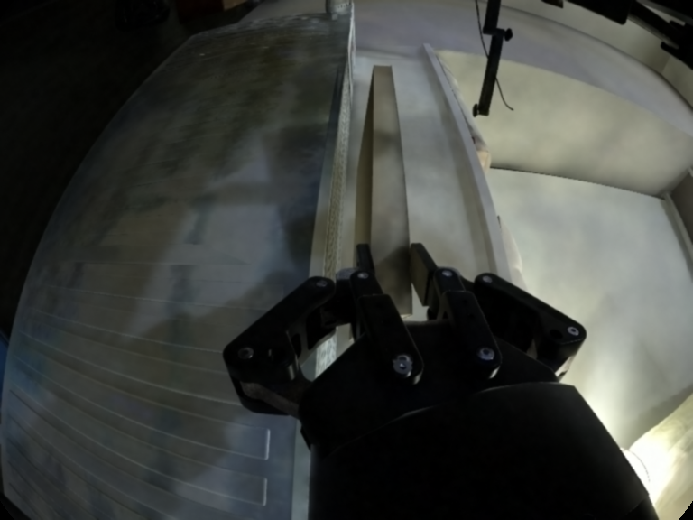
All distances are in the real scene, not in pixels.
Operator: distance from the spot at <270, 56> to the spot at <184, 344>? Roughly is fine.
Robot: 45 cm
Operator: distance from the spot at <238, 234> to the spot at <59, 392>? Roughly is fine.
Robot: 25 cm
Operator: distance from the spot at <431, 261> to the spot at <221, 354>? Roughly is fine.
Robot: 15 cm
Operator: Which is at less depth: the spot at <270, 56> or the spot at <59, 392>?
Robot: the spot at <59, 392>
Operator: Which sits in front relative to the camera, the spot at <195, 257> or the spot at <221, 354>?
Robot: the spot at <221, 354>
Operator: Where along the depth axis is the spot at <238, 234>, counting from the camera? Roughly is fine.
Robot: 22 cm
